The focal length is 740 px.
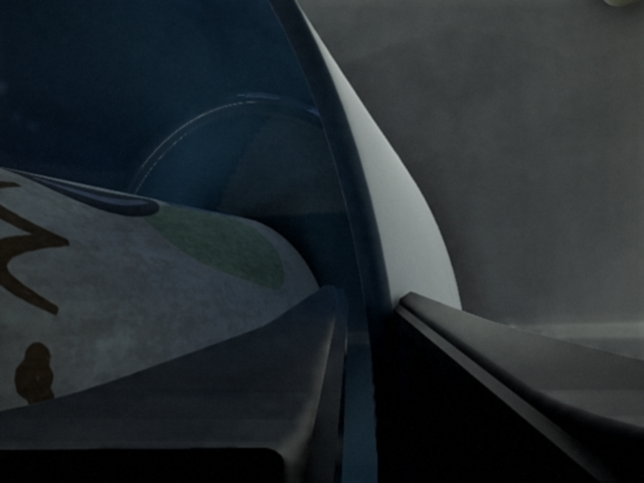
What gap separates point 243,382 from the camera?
0.04 metres

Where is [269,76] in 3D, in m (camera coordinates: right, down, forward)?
(-0.011, -0.034, 0.156)

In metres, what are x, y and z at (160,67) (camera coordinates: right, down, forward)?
(-0.037, -0.039, 0.169)

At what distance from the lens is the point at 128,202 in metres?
0.13

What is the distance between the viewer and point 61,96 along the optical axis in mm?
178

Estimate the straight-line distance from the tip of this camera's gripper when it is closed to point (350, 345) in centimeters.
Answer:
5.5

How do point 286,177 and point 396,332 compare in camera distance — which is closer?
point 396,332

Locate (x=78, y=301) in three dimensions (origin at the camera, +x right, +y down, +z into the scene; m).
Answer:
(-0.034, 0.008, 0.104)

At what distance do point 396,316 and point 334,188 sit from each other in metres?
0.09

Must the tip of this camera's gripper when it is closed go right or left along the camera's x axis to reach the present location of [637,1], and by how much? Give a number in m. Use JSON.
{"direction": "right", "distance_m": 0.046}

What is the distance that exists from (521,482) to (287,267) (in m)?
0.12

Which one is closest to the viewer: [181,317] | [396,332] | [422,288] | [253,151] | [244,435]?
[244,435]

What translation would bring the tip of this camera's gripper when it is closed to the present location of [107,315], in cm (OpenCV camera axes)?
(-3.5, 0.1, 0.9)

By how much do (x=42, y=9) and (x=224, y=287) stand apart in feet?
0.25

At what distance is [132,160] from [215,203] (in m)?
0.03

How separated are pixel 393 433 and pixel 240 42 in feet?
0.32

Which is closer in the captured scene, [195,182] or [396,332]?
[396,332]

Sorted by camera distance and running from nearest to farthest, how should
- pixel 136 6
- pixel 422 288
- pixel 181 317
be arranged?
pixel 422 288
pixel 181 317
pixel 136 6

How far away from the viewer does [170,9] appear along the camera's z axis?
14.6 cm

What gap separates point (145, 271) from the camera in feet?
0.38

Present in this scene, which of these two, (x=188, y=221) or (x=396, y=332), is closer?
(x=396, y=332)

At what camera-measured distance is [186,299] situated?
0.398ft

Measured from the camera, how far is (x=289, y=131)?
16.4 centimetres

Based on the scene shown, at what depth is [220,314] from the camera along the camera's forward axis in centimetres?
12.7

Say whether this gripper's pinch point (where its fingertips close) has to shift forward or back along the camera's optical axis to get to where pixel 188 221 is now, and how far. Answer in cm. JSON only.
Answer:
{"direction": "forward", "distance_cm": 4.1}

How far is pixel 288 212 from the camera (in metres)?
0.16
